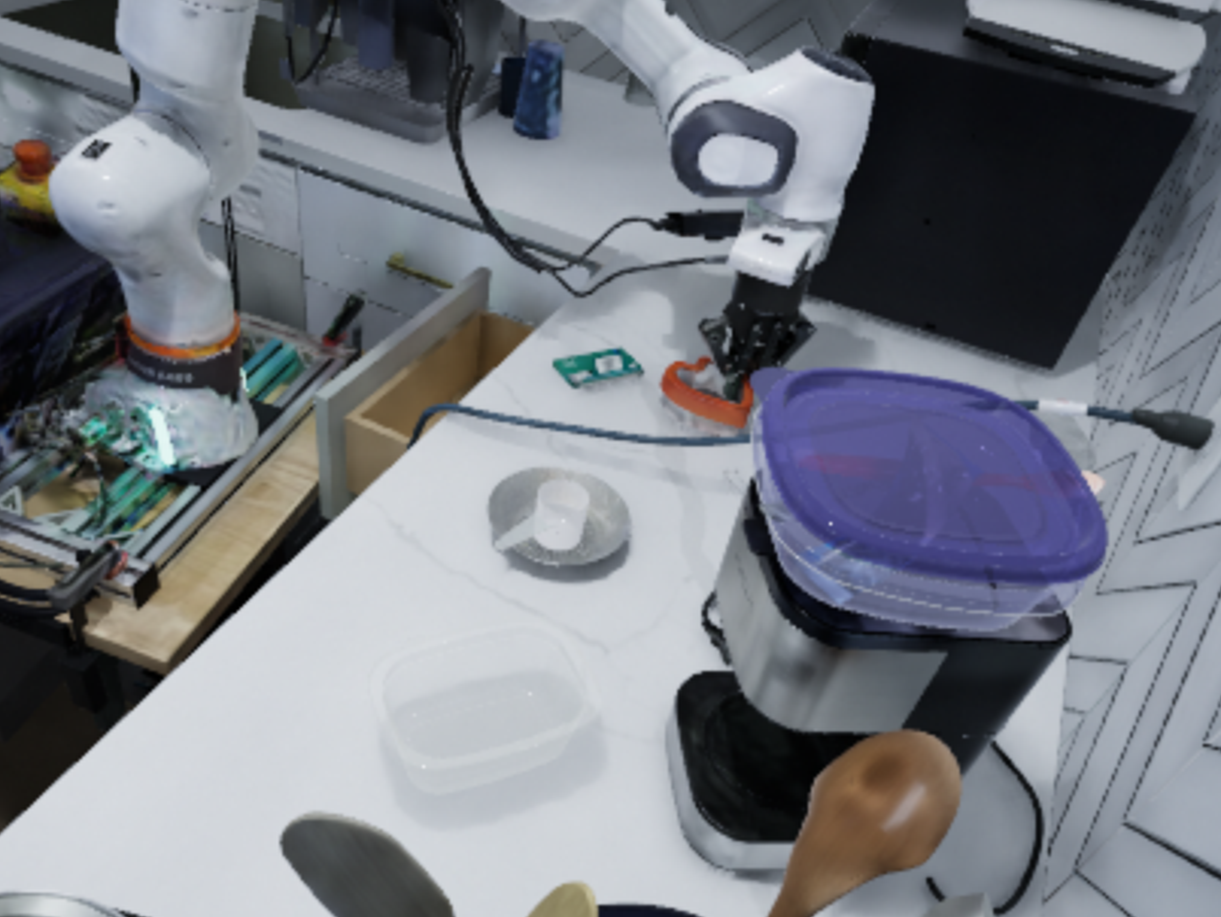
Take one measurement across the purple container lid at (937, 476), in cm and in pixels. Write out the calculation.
Actual size ≈ 17.1 cm
Edge pixels: (766, 455), (1096, 496)
Size in the image = √((1096 - 766)² + (496 - 455)²) = 333 px
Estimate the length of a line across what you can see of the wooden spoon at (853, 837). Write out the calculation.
Actual size ≈ 5.8 cm
Edge pixels: (820, 773), (875, 877)
Size in the image = √((875 - 820)² + (877 - 773)²) = 118 px
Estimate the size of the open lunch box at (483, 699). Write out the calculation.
Actual size ≈ 15.7 cm
Edge pixels: (382, 733), (588, 664)
Size in the image = √((588 - 382)² + (733 - 664)²) = 217 px
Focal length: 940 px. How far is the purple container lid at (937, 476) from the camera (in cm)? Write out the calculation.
Distance from the camera = focal length × actual size / size in the image = 940 × 17.1 / 333 = 48.3 cm
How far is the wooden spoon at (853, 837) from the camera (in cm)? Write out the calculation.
Distance from the camera = focal length × actual size / size in the image = 940 × 5.8 / 118 = 46.2 cm
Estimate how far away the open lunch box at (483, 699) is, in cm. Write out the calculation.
Distance from the camera = focal length × actual size / size in the image = 940 × 15.7 / 217 = 68.0 cm
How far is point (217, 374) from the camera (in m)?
1.06
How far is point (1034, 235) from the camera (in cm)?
109.6
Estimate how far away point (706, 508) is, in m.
0.94
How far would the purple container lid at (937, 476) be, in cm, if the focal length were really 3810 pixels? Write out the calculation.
Distance from the camera = focal length × actual size / size in the image = 3810 × 17.1 / 333 = 195.6 cm
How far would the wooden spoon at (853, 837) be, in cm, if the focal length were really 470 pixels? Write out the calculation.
Distance from the camera = focal length × actual size / size in the image = 470 × 5.8 / 118 = 23.1 cm
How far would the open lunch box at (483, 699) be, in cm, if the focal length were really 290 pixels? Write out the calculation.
Distance from the camera = focal length × actual size / size in the image = 290 × 15.7 / 217 = 21.0 cm
